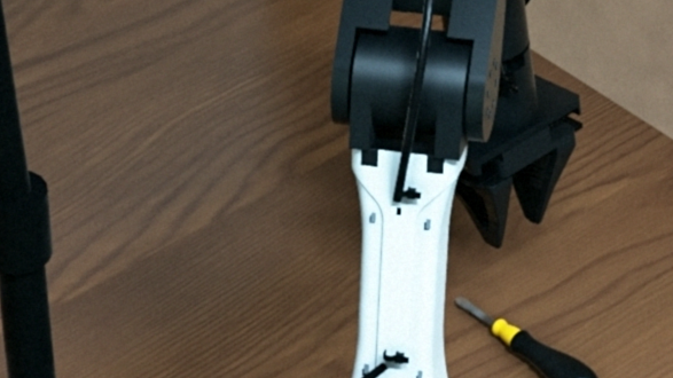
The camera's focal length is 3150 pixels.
Need to know the nearer one: the point at <239, 361> or the point at <85, 15>. -> The point at <239, 361>.
Is the point at <189, 291> in excess of 320 centimetres from the lens? (Y/N) -> N.
Estimate how far from the lens the point at <188, 158> is. (in cm) -> 244 centimetres.
From where this photo was taken, how far away is the point at <651, 298> in cm? -> 229 centimetres.
Find the depth of the point at <344, 167>. (in cm) -> 242 centimetres.
How far is the point at <164, 203> from where the picture was taken in cm? -> 239 centimetres.
